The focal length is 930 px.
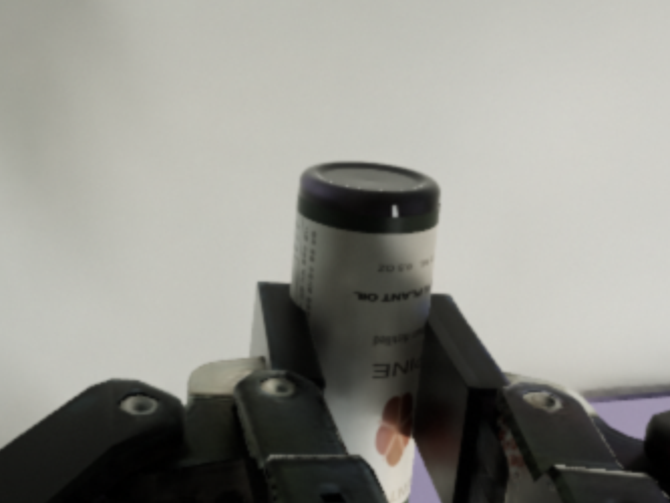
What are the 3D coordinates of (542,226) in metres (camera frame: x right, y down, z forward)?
(0.057, -0.008, 0.270)

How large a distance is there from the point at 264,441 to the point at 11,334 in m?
0.167

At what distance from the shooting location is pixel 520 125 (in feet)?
0.852

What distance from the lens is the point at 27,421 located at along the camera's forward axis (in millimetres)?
266

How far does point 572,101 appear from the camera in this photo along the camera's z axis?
0.260m

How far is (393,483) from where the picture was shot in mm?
165

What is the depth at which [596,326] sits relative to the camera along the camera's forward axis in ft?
0.929

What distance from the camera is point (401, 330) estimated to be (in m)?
0.156

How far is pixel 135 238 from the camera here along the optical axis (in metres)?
0.253

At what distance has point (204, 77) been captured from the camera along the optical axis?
9.52 inches

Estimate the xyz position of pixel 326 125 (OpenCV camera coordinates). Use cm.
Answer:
(-0.2, -3.4, 25.1)

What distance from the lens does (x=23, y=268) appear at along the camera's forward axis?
25.1cm

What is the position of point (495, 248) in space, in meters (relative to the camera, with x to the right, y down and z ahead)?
(0.044, -0.002, 0.271)
